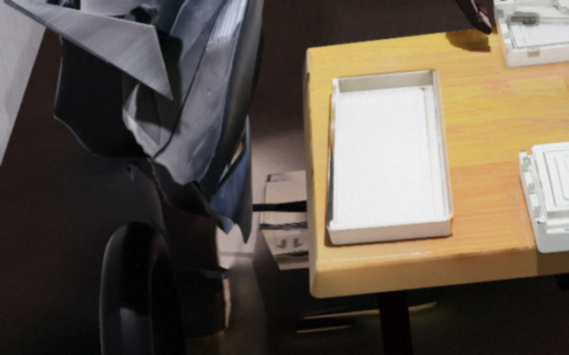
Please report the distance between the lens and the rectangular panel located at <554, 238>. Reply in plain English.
I'd say 2.13 m.
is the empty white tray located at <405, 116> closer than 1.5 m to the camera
No
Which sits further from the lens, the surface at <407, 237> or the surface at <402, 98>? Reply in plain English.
The surface at <402, 98>, I'd say.
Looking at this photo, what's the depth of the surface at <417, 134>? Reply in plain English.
2.48 m from the camera.
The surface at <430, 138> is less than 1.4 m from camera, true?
No
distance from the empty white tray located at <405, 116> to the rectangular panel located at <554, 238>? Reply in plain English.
That's roughly 0.48 m.
